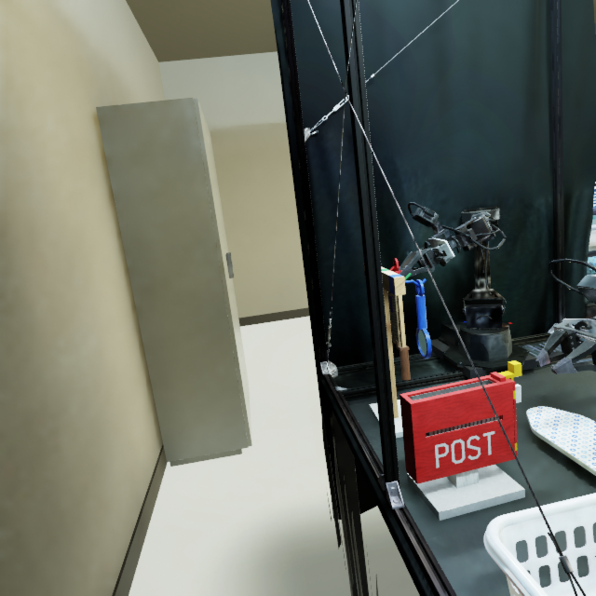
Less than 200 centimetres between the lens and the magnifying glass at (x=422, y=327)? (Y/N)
Y

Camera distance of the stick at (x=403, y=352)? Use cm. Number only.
104.4

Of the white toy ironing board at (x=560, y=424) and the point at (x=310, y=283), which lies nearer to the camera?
white toy ironing board at (x=560, y=424)

